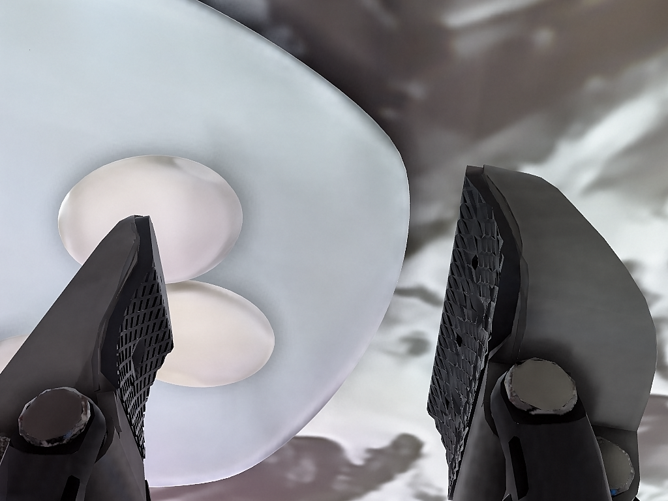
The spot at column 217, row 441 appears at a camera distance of 23.6 centimeters.
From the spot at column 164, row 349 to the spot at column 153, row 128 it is 5.6 centimeters.
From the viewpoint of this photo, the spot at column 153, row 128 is 15.5 centimeters away.
